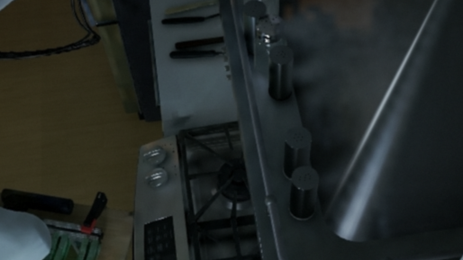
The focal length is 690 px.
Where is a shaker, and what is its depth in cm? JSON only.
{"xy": [299, 204], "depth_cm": 82.3}
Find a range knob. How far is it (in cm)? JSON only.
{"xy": [158, 175], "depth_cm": 176.2}
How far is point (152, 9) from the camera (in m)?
2.10
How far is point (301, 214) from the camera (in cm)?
84.5
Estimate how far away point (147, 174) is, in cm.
176.5
